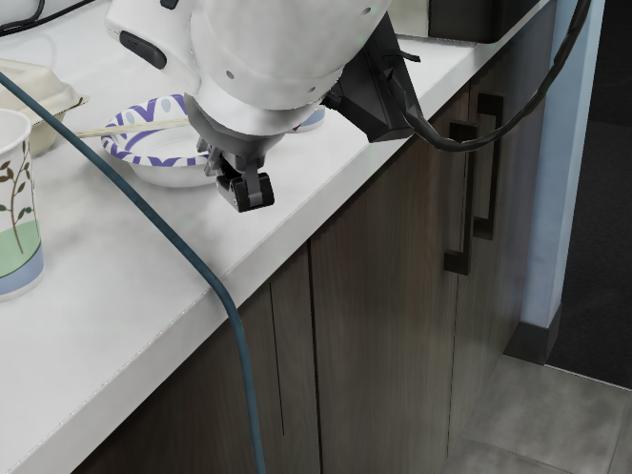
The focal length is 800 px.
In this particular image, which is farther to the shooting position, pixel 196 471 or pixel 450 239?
pixel 450 239

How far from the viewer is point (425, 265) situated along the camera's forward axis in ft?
3.366

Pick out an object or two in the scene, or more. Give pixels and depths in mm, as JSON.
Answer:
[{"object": "dark cable", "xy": [202, 268], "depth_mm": 552}, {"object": "wooden chopsticks", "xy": [132, 129], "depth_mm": 684}]

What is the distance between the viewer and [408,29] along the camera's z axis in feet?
3.206

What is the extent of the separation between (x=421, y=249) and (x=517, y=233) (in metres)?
0.537

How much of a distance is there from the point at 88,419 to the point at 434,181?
1.993 ft

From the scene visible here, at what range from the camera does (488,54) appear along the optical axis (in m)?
1.012

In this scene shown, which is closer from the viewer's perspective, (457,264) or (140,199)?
(140,199)

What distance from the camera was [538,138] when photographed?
4.766 ft

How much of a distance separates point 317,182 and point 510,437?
1057 millimetres

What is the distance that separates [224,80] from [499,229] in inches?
39.33

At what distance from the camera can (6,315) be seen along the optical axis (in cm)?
53.9

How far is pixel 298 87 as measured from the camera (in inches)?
16.25

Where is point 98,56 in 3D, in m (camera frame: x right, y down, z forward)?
(-0.265, -0.220, 0.979)

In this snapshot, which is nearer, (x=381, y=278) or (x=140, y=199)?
(x=140, y=199)

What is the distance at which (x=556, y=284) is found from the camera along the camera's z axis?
5.397 feet

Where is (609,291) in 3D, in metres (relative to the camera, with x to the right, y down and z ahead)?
(0.722, 0.134, 1.950)

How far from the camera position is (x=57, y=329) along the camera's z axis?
0.523m
